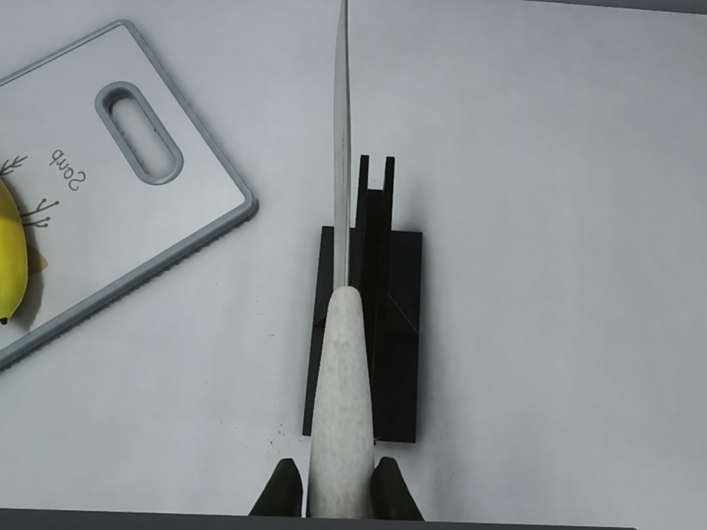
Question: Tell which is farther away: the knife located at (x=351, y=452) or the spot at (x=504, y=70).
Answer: The spot at (x=504, y=70), I'd say.

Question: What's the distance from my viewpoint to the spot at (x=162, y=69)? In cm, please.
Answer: I'd say 45.7 cm.

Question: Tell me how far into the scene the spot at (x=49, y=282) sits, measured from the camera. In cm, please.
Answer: Looks like 39.6 cm.

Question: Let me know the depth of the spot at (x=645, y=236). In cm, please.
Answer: That's 41.9 cm.

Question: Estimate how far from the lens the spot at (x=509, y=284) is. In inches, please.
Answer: Approximately 16.0 in.

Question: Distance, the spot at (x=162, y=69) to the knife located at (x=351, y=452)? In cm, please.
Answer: Approximately 41.9 cm.

